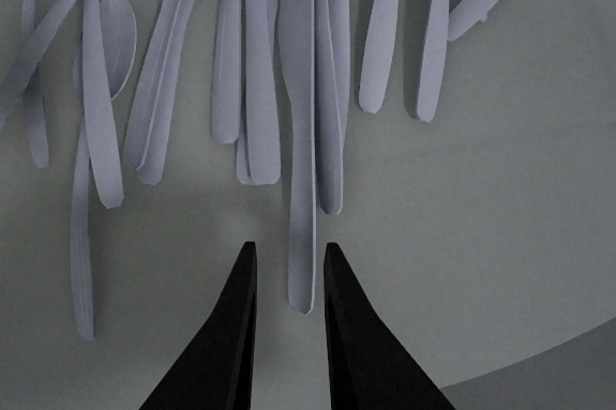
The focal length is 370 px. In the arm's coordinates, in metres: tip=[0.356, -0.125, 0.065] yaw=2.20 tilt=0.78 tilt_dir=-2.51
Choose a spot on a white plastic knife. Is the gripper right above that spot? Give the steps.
White plastic knife: pixel (301, 5)
Spot straight below the gripper: (289, 242)
Offset right in the picture ≈ 0.005 m
Offset up in the picture ≈ 0.089 m
Picture right, in the arm's axes = (cos(yaw), sin(yaw)) = (cos(2.20), sin(2.20)) = (-0.589, 0.808)
Picture up, in the arm's axes = (-sin(yaw), cos(yaw)) = (-0.808, -0.589)
Move = offset right × picture right + offset up × picture up = 0.005 × (-0.589, 0.808) + 0.089 × (-0.808, -0.589) = (-0.075, -0.048) m
Goal = tip + move = (0.356, -0.125) + (-0.075, -0.048) = (0.281, -0.173) m
Distance to move = √((-0.075)² + (-0.048)²) = 0.089 m
Lined up (within 0.02 m)? 0.089 ≥ 0.02, so no
